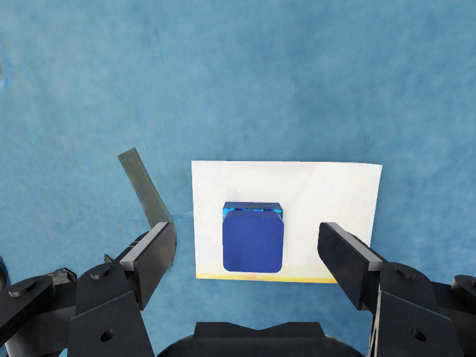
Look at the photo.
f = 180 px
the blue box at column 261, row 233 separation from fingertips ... 66 millimeters
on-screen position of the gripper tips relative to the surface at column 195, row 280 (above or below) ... above
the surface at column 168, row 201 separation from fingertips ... 139 millimeters
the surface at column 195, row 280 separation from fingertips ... 171 millimeters
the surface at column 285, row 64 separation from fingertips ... 173 millimeters
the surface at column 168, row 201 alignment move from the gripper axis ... left 90 millimeters, down 16 millimeters
